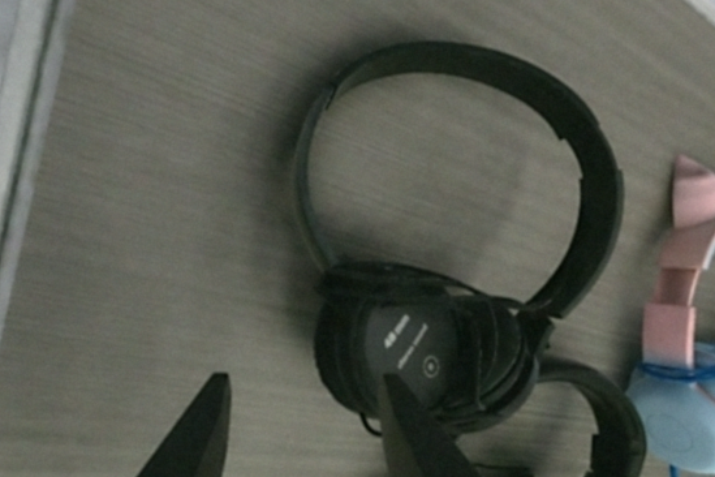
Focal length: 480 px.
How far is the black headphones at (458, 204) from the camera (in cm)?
21.9
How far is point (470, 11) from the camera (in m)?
0.24
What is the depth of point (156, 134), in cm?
20.1
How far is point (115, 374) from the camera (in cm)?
21.6
